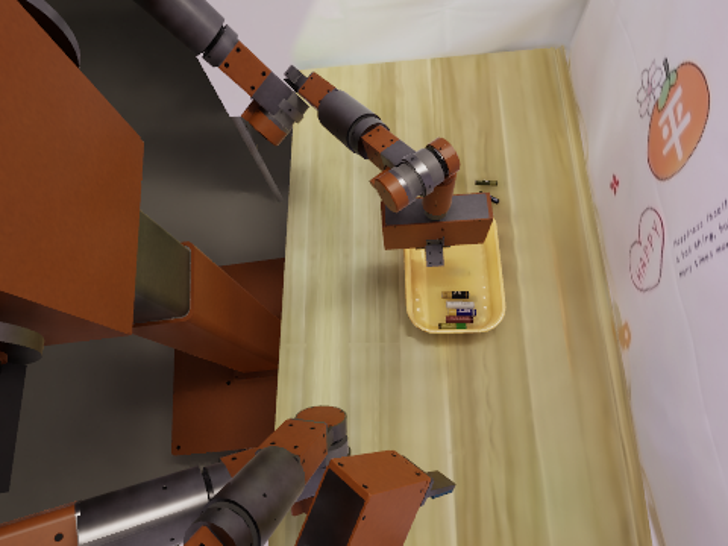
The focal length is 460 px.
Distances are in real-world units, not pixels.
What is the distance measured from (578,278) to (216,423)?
102.1cm

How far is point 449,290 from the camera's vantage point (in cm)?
88.0

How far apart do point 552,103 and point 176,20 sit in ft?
2.521

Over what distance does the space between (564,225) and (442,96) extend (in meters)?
0.392

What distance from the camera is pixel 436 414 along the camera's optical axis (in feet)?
2.663

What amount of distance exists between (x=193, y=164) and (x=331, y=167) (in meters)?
1.155

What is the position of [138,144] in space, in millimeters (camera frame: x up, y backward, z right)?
(170, -592, -299)

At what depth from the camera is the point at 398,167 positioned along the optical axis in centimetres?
52.6

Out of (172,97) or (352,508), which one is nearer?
(352,508)

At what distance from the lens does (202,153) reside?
6.325ft

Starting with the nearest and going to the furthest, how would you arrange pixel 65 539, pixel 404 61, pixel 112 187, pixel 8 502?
pixel 65 539 → pixel 112 187 → pixel 404 61 → pixel 8 502

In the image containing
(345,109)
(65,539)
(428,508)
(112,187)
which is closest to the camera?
(65,539)

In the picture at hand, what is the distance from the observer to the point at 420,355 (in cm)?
84.7

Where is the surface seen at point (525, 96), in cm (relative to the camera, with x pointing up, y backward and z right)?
(38.5, -100.9, 35.1)

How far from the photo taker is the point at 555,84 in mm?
1013

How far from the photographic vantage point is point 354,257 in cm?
92.1

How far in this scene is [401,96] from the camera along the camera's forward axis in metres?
1.038

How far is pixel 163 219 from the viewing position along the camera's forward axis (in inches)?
72.46

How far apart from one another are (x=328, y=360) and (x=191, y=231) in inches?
46.80

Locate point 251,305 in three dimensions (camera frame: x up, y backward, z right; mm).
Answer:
(-76, -1046, -263)

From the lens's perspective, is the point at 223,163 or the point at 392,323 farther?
the point at 223,163

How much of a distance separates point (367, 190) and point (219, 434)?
2.710ft

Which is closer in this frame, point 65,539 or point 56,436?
point 65,539
